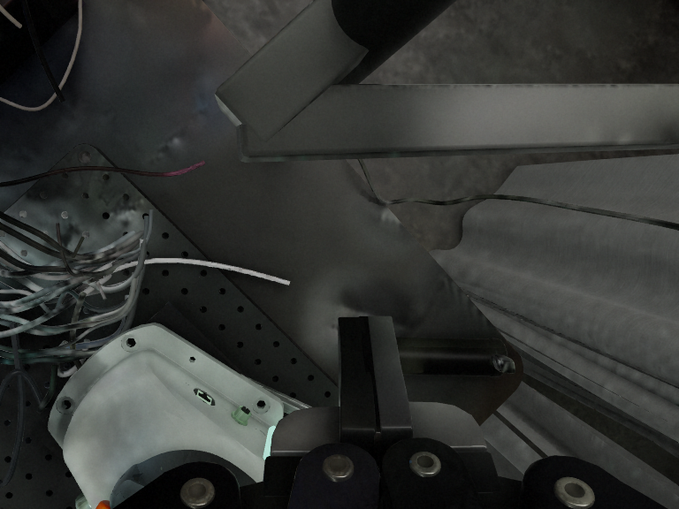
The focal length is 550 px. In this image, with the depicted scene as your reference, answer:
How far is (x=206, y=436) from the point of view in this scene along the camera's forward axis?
437 mm

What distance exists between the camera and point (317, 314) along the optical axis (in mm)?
576

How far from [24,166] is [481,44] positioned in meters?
1.345

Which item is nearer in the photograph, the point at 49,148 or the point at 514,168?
the point at 49,148

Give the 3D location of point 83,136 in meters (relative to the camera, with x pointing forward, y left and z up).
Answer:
(0.523, 0.242, 0.112)

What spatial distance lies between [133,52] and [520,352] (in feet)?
3.260

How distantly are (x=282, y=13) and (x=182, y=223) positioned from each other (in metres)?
1.106

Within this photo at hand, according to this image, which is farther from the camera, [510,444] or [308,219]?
[510,444]

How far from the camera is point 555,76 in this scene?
62.62 inches

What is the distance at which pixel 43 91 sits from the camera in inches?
20.21

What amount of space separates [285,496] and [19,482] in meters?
0.570

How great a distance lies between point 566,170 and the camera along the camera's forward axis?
130.0 centimetres

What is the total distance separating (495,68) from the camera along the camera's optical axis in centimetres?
156.4

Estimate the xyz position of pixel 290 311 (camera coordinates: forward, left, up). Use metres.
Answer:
(0.571, 0.051, -0.059)

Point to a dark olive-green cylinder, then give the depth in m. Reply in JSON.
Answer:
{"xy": [421, 349], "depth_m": 0.560}

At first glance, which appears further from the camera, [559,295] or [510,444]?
[559,295]

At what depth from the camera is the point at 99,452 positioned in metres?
0.433

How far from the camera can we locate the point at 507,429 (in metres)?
0.886
